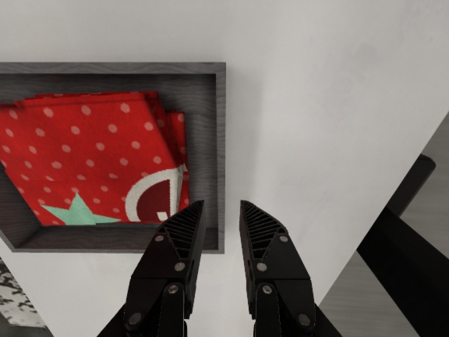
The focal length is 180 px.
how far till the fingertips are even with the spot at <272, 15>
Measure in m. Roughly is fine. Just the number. 0.07
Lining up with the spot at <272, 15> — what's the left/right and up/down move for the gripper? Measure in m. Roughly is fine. right: 0.04 / up: 0.16
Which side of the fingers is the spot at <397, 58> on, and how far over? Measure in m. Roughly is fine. right: 0.17
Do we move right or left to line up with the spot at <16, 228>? left
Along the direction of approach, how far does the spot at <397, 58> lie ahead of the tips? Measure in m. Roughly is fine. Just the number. 0.07
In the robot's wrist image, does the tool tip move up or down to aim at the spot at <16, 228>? down
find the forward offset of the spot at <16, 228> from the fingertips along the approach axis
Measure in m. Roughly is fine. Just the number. 0.08
